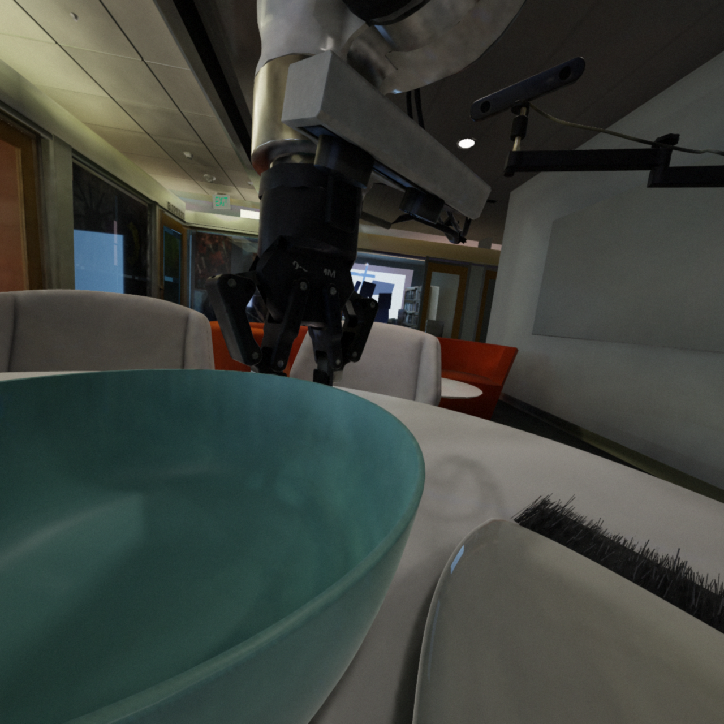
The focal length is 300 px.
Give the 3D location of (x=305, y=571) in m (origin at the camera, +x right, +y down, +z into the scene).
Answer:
(-0.023, 0.084, 0.118)

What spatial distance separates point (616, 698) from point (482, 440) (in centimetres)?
24.8

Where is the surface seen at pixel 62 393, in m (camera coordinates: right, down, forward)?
(-0.139, 0.015, 0.138)

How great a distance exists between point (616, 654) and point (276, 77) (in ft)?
0.932

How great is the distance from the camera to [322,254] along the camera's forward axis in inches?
8.49

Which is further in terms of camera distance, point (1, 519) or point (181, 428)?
point (181, 428)

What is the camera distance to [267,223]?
0.196 m

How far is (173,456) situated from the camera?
167 millimetres

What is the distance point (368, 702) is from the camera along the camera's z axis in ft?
0.282

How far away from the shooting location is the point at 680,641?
0.262ft

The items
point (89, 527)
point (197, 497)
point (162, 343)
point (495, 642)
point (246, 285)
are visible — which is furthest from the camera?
point (162, 343)

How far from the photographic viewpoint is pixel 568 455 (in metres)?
0.285

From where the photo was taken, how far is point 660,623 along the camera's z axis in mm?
85

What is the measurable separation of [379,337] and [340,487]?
104.0cm

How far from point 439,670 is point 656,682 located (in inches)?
1.92

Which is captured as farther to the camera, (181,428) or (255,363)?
(255,363)

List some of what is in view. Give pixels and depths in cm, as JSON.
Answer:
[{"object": "white dustpan brush", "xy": [500, 617], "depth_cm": 8.0}]

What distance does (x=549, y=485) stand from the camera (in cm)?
22.4
